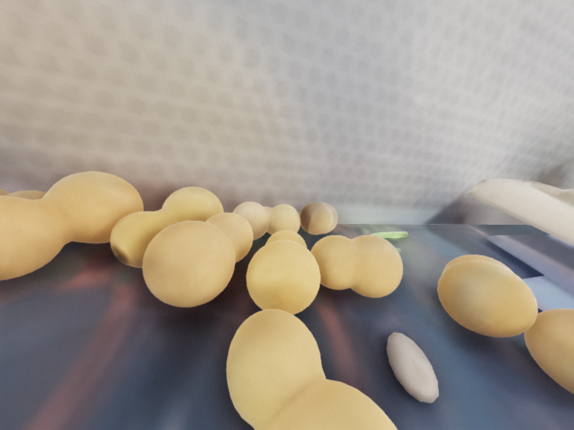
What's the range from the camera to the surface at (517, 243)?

About 6.6 inches from the camera.

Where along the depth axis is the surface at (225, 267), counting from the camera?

Its depth is about 2.5 inches.

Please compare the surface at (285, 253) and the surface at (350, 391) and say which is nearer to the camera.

The surface at (350, 391) is in front.

